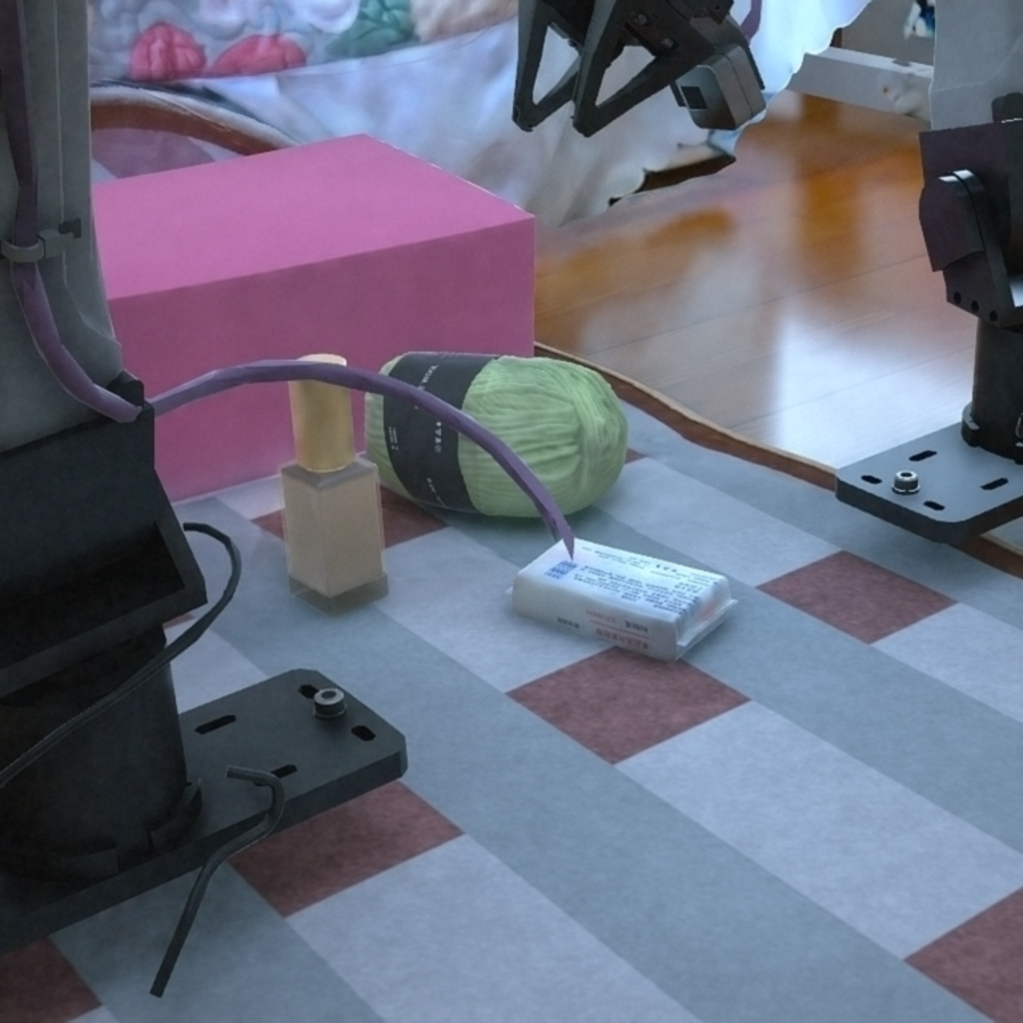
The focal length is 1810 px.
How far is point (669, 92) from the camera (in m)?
1.306
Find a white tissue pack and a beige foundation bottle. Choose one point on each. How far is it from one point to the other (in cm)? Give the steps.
White tissue pack: pixel (629, 590), depth ≈ 73.2 cm
Beige foundation bottle: pixel (340, 528), depth ≈ 75.4 cm
Difference across the image ≈ 12.2 cm
Depth difference = 75.4 - 73.2 = 2.2 cm
Straight-line distance = sqrt(difference across the image^2 + depth difference^2) = sqrt(12.2^2 + 2.2^2) = 12.4 cm
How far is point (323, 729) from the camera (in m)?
0.603
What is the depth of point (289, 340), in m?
0.875
